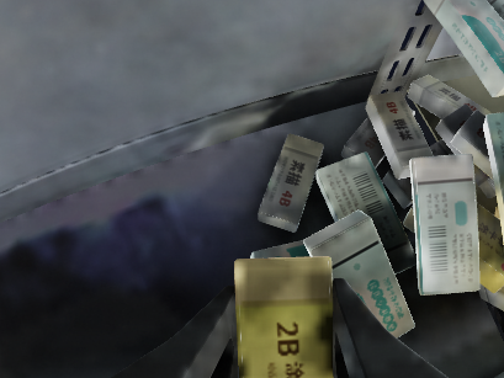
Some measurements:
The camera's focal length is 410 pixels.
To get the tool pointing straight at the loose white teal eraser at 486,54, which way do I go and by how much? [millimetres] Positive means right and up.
+74, +60
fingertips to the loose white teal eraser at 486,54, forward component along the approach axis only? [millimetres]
63
